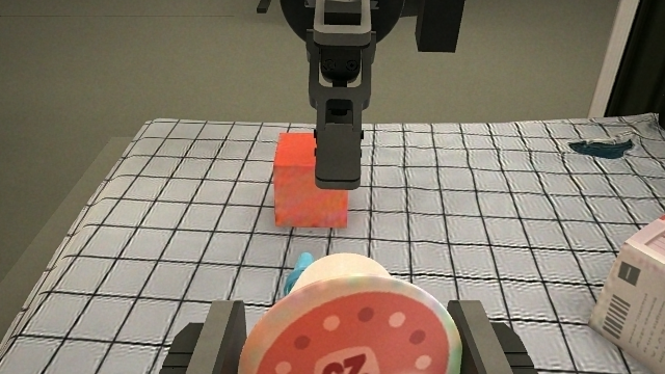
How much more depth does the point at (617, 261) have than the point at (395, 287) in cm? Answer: 27.6 centimetres
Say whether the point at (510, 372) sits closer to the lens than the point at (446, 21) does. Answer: yes
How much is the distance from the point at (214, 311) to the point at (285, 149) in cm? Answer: 40.9 centimetres
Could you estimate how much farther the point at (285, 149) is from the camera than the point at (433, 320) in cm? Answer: 41.2 centimetres
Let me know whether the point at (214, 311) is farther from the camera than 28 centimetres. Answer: no
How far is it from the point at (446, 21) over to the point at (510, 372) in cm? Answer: 28.7 centimetres
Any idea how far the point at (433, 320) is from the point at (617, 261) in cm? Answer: 32.9 centimetres
